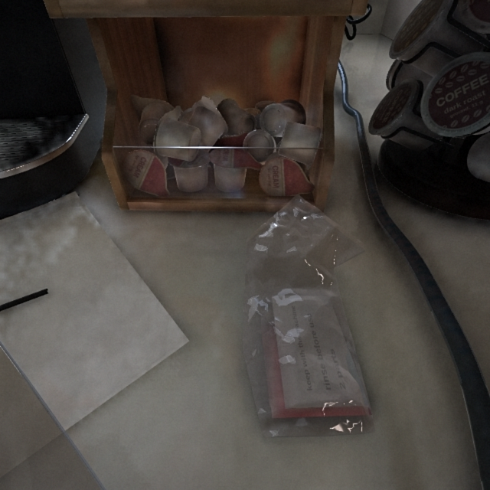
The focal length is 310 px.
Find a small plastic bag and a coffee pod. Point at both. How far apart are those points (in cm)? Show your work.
Small plastic bag: at (310, 320), depth ≈ 16.0 cm
Coffee pod: at (389, 110), depth ≈ 25.6 cm
Offset in the image plane ≈ 17.5 cm
Depth offset = 25.6 - 16.0 = 9.6 cm
Distance = sqrt(offset in the image plane^2 + depth offset^2) = sqrt(17.5^2 + 9.6^2) = 20.0 cm
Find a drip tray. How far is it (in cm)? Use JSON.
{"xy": [37, 149], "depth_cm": 25.4}
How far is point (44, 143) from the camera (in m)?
0.262
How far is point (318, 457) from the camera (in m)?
0.129
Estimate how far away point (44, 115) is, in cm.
30.8
